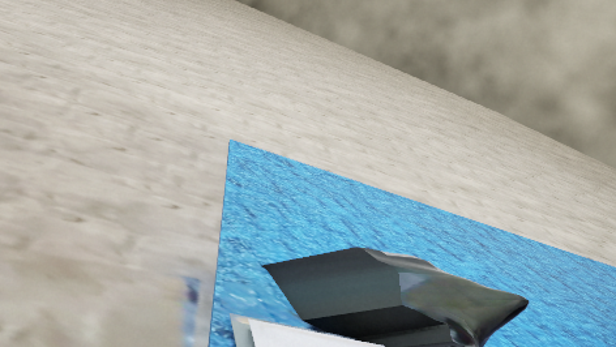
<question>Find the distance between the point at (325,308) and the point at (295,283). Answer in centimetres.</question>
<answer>Roughly 5.4 centimeters.</answer>
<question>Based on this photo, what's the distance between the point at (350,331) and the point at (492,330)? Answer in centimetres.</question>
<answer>Roughly 13.2 centimeters.</answer>
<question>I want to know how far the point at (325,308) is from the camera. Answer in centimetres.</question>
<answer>Roughly 65.8 centimeters.</answer>
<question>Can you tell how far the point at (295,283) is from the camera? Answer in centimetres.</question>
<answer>Roughly 70.0 centimeters.</answer>
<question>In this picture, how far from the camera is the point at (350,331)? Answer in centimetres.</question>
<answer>Roughly 64.9 centimeters.</answer>
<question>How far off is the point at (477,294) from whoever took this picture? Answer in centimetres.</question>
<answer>Roughly 62.3 centimeters.</answer>
